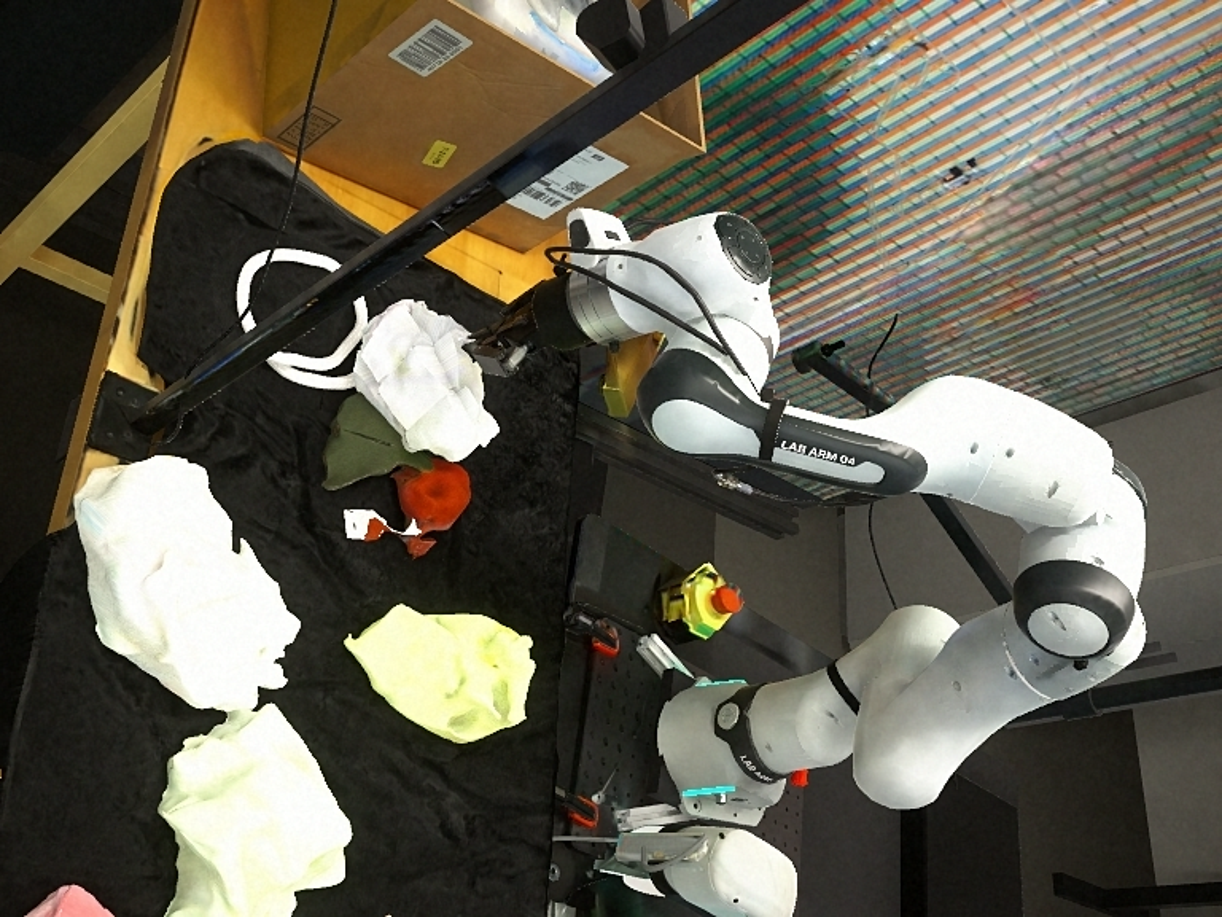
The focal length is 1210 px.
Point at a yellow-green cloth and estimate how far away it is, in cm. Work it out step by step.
Pixel: (443, 677)
Endpoints: (359, 663), (527, 687)
Span in the image = √((527 − 359)² + (687 − 663)²) = 170 px
True span ≈ 17.5 cm
Depth = focal length × true span / span in the image = 1210 × 17.5 / 170 = 124.6 cm
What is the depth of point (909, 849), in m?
1.976
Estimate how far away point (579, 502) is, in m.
2.864
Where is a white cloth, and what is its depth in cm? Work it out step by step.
Pixel: (441, 389)
Endpoints: (376, 315), (483, 447)
Span in the image = √((483 − 376)² + (447 − 315)²) = 170 px
True span ≈ 19.0 cm
Depth = focal length × true span / span in the image = 1210 × 19.0 / 170 = 135.2 cm
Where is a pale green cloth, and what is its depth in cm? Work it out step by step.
Pixel: (233, 788)
Endpoints: (164, 817), (338, 806)
Span in the image = √((338 − 164)² + (817 − 806)²) = 174 px
True span ≈ 14.5 cm
Depth = focal length × true span / span in the image = 1210 × 14.5 / 174 = 100.8 cm
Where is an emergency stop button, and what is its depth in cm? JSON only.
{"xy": [696, 596], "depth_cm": 167.6}
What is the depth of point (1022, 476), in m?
1.061
